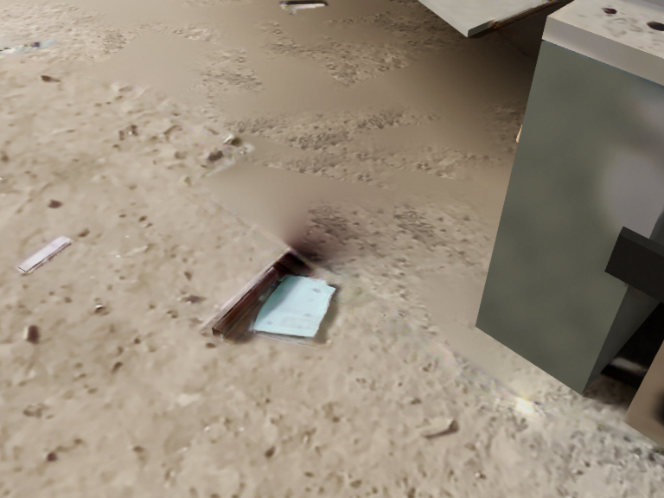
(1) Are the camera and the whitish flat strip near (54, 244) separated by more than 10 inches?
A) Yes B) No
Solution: A)
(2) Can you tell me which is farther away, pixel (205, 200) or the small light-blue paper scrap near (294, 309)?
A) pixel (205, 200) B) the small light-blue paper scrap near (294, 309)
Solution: A)
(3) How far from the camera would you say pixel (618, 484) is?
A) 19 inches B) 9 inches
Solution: A)
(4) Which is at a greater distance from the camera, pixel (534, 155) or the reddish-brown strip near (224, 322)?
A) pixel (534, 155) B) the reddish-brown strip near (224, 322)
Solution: B)
